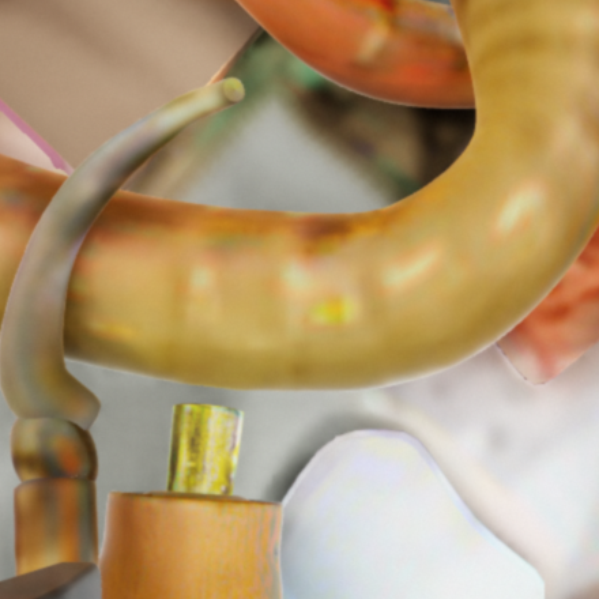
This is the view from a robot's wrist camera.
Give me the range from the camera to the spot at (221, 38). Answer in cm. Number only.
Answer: 29.7
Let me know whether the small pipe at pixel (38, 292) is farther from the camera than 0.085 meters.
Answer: Yes.
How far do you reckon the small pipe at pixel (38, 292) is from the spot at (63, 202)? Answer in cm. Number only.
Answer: 1.7
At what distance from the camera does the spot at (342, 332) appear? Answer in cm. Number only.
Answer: 19.4
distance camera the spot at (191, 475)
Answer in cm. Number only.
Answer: 20.8
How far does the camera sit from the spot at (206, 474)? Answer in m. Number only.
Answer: 0.208
